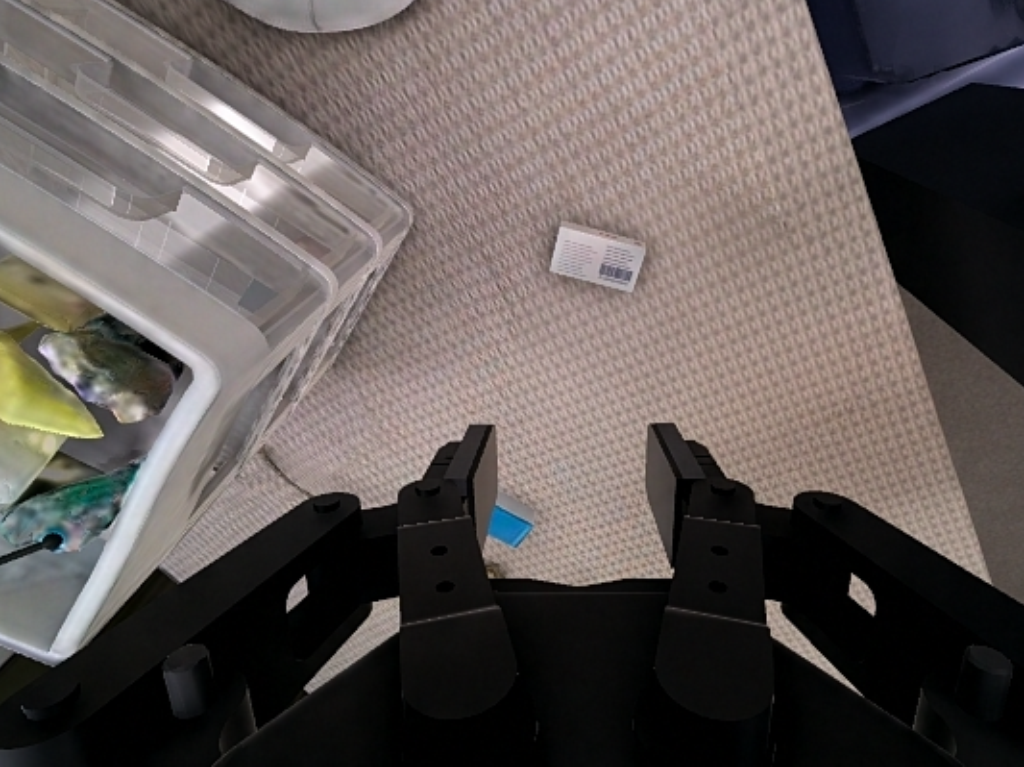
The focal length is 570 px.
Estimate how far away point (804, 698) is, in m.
0.066
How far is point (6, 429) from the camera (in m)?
0.191
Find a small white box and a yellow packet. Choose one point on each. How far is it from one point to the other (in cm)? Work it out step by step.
Small white box: at (609, 258), depth ≈ 35.9 cm
Yellow packet: at (41, 404), depth ≈ 18.2 cm
Gap in the image plane ≈ 21.7 cm
Depth gap = 35.9 - 18.2 = 17.7 cm
Total distance = √(gap in the image plane² + depth gap²) = √(21.7² + 17.7²) = 28.0 cm
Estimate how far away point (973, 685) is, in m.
0.071
